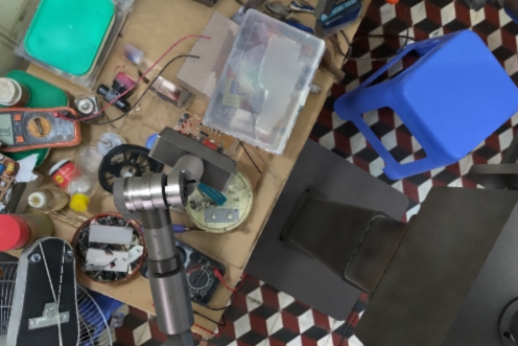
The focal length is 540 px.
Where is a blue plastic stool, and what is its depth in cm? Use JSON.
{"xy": [426, 99], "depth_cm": 142.4}
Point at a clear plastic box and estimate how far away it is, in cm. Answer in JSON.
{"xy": [276, 92], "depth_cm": 106.0}
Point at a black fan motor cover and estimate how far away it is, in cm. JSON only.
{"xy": [104, 163], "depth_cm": 107.0}
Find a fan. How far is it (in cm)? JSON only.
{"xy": [42, 281], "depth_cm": 99.6}
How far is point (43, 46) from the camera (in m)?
1.030
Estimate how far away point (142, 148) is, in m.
1.094
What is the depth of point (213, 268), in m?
1.147
